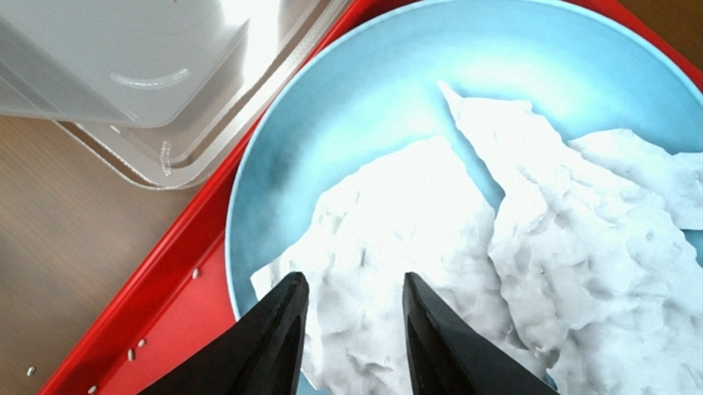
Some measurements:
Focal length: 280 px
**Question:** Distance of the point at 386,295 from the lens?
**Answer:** The point at 386,295 sits about 11.3 centimetres away.

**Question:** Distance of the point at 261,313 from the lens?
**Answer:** The point at 261,313 sits about 6.3 centimetres away.

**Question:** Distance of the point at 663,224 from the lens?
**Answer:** The point at 663,224 sits about 9.7 centimetres away.

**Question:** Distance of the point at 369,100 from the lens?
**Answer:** The point at 369,100 sits about 11.9 centimetres away.

